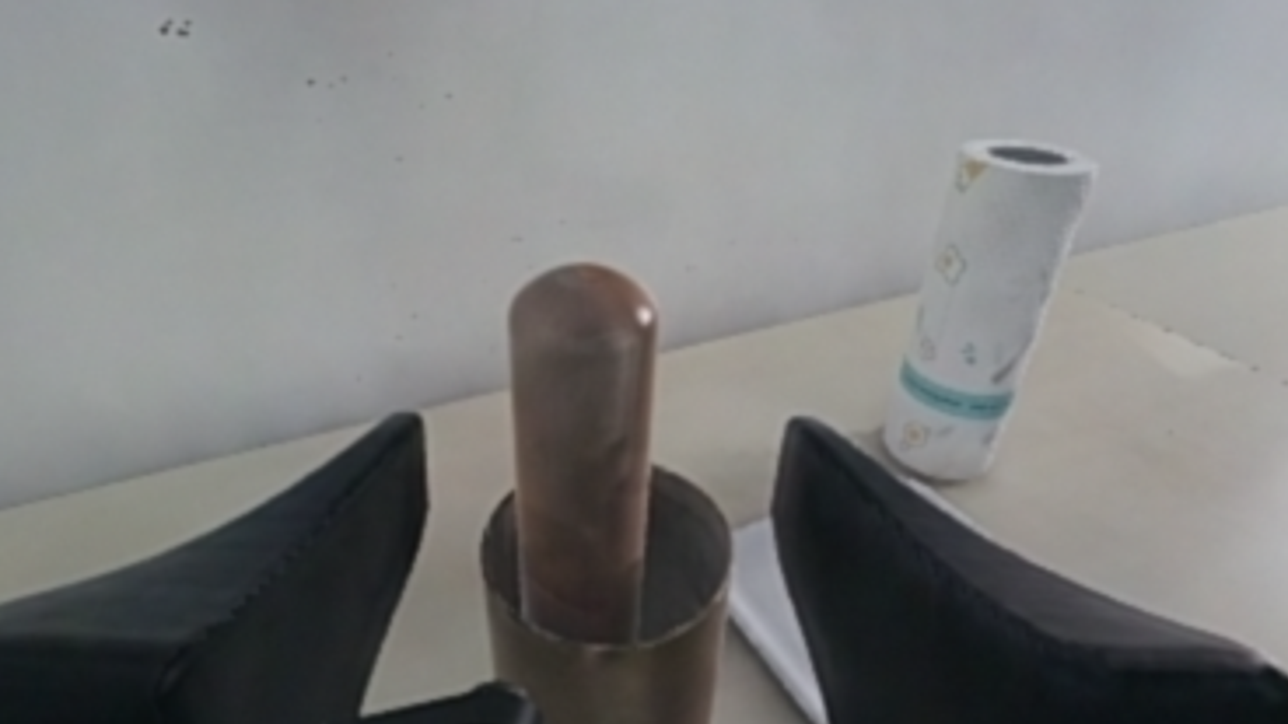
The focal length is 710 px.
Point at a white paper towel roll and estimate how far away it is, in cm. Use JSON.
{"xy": [988, 334], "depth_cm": 48.8}
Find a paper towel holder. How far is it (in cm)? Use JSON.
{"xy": [600, 320], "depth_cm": 11.2}
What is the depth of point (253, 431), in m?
0.566
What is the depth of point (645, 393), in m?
0.122
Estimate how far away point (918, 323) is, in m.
0.529
